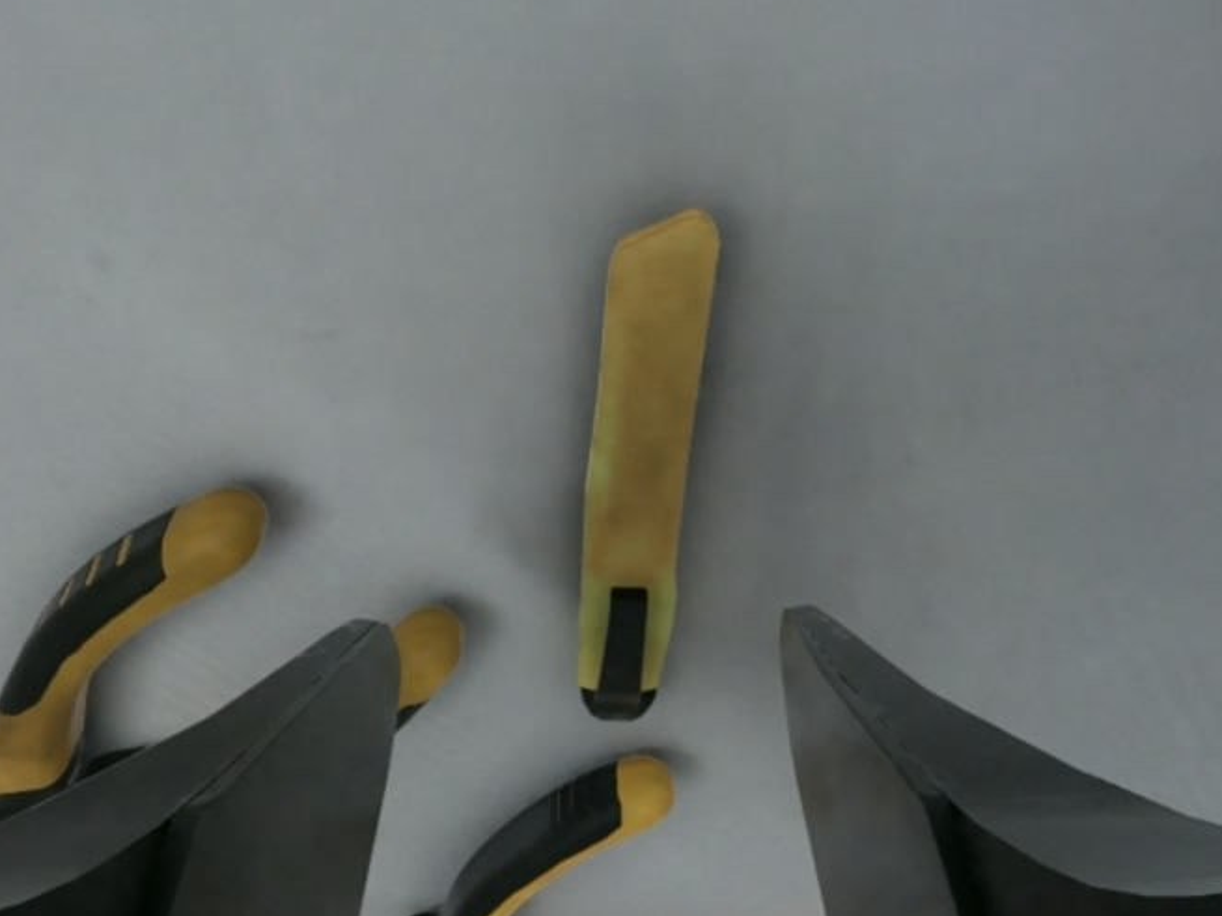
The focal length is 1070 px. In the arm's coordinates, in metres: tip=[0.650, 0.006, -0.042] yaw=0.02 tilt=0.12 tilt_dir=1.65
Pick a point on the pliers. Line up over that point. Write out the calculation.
Pliers: at (47, 698)
Spot straight below the gripper: (586, 455)
Gap right in the image ~ -0.089 m
Gap up in the image ~ -0.035 m
Image right, in the arm's axes = (cos(yaw), sin(yaw)) = (cos(0.02), sin(0.02)) = (1.000, 0.020)
Image up, in the arm's axes = (-sin(yaw), cos(yaw)) = (-0.020, 1.000)
Move = gap right * image right + gap up * image up = -0.089 * (1.000, 0.020) + (-0.035) * (-0.020, 1.000) = (-0.088, -0.037) m
New position = tip + move = (0.650, 0.006) + (-0.088, -0.037) = (0.562, -0.031) m
Distance to move = sqrt((-0.088)**2 + (-0.037)**2) = 0.095 m
Lined up before moving (within 0.02 m)? 0.095 >= 0.02, so no
